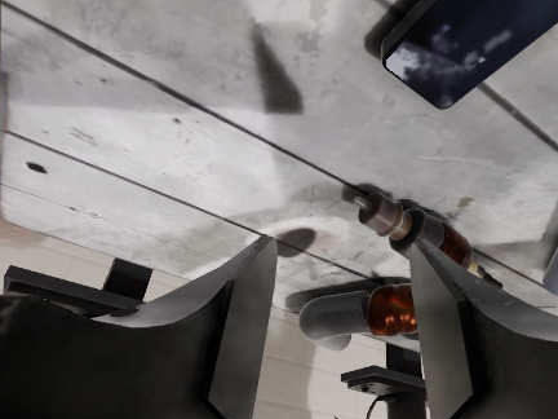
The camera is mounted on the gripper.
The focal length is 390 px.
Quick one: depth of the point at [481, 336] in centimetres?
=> 7.6
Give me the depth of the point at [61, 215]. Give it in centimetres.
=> 30.8
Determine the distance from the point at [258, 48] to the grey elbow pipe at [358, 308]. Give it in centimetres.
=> 23.2
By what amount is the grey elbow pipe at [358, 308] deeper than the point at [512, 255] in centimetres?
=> 5.0
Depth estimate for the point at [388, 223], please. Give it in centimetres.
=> 22.6
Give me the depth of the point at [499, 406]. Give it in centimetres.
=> 6.8
